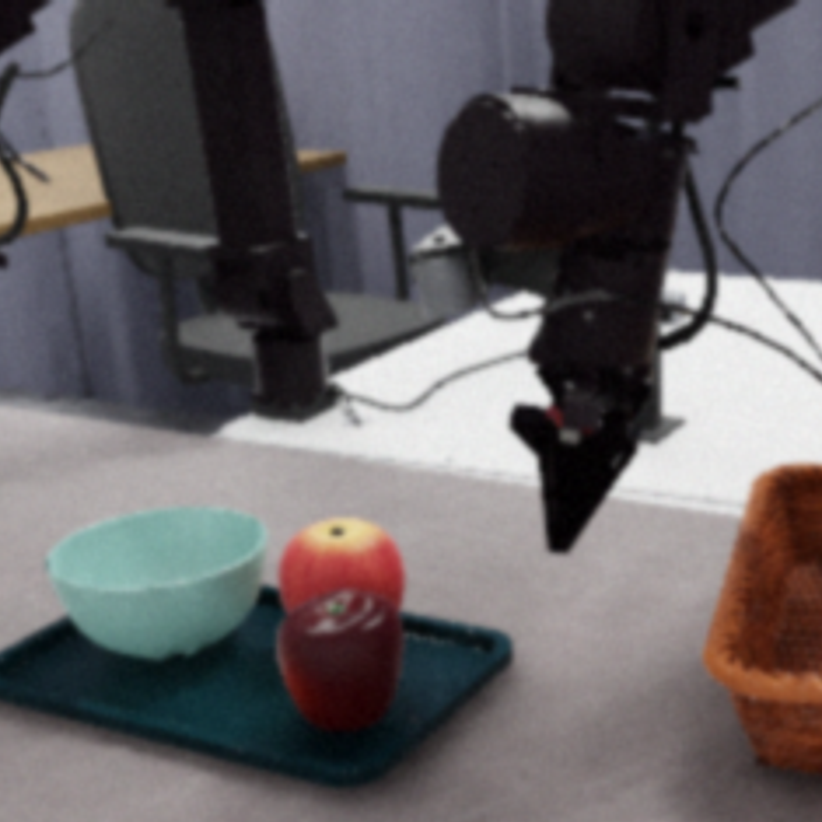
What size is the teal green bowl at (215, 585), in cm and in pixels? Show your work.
Real size ≈ 10.8 cm
Edge pixels: (53, 582), (262, 582)
Size in the image = 262 - 53 = 209 px
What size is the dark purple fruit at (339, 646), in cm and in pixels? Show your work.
Real size ≈ 6.9 cm
Edge pixels: (339, 592), (339, 731)
Size in the image = 731 - 592 = 139 px
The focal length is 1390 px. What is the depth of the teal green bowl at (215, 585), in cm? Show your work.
Distance = focal length · real size / size in the image = 1390 · 10.8 / 209 = 71.8 cm
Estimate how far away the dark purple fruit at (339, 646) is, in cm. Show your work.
Distance = focal length · real size / size in the image = 1390 · 6.9 / 139 = 69.0 cm
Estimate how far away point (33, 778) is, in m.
0.674
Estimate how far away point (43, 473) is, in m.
1.087
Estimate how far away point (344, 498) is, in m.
1.021
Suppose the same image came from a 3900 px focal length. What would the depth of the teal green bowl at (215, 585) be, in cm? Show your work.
Distance = focal length · real size / size in the image = 3900 · 10.8 / 209 = 201.5 cm
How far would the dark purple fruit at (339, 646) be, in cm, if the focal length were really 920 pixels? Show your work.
Distance = focal length · real size / size in the image = 920 · 6.9 / 139 = 45.7 cm
